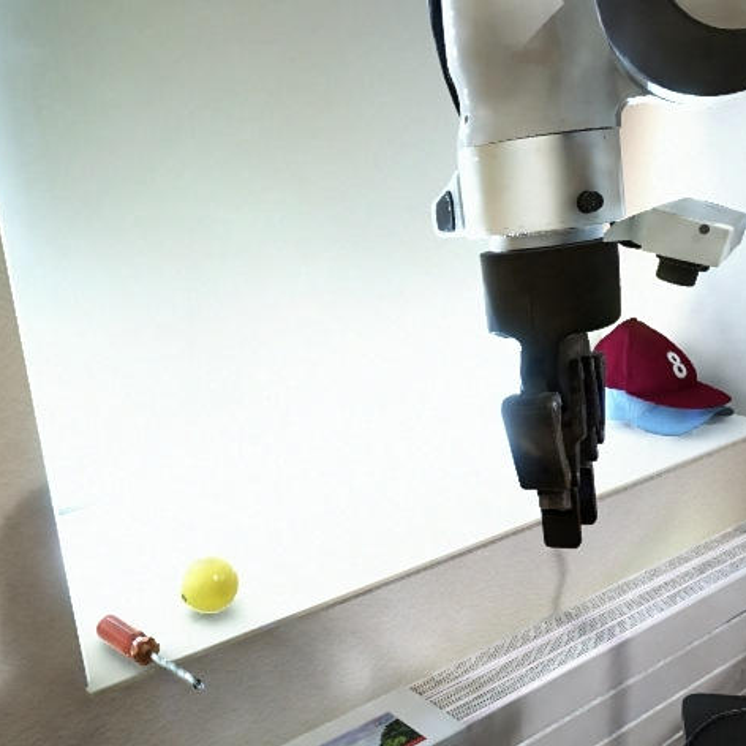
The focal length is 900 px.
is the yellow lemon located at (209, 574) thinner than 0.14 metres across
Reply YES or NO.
YES.
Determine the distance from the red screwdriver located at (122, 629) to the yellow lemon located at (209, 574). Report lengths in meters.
0.110
